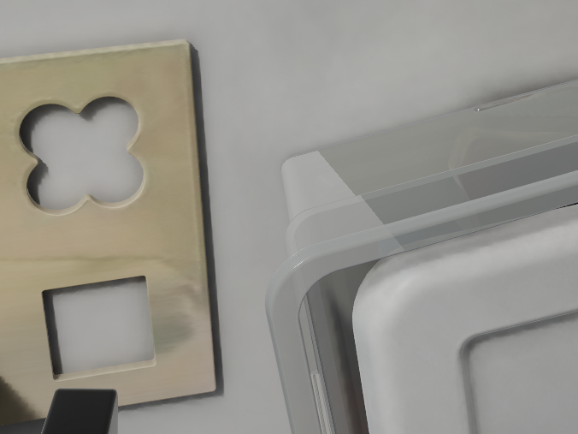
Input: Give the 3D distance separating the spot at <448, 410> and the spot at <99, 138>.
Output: 14.7 centimeters.
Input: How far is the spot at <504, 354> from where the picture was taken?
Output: 35.1 centimeters.
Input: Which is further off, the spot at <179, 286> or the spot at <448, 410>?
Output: The spot at <179, 286>.
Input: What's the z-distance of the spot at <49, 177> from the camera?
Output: 42.1 centimeters.
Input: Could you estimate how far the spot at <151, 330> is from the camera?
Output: 44.7 centimeters.
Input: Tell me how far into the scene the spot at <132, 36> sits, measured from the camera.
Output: 40.8 centimeters.
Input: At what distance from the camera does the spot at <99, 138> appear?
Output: 41.9 centimeters.
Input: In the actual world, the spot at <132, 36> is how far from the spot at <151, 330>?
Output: 10.3 centimeters.
